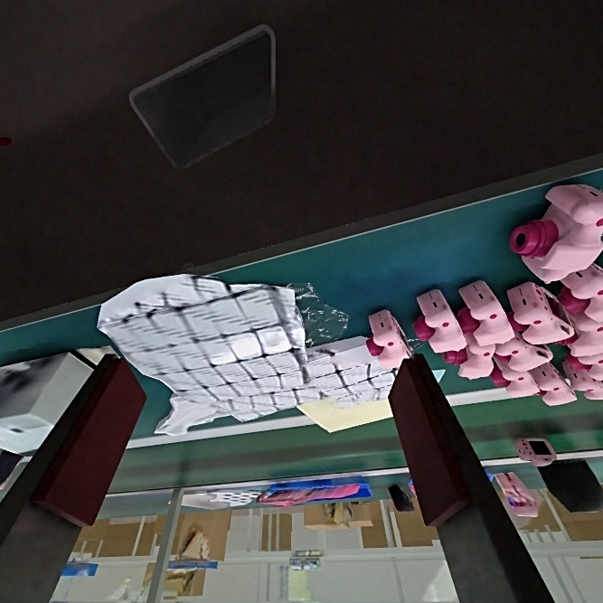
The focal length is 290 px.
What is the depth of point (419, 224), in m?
0.30
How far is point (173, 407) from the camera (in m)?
0.54
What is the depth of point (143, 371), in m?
0.45
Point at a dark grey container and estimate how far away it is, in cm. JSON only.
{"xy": [212, 87], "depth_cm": 79.9}
